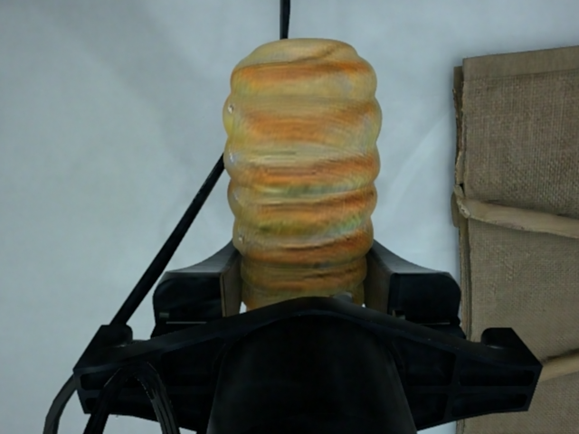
Pixel <341, 249> lies at a distance from the long bread @ <299, 131> of about 5.3 centimeters.
The distance between the camera and the long bread @ <299, 131> comes out to 15.7 centimeters.
In camera coordinates, pixel <299, 353> has a depth of 10.6 centimeters.
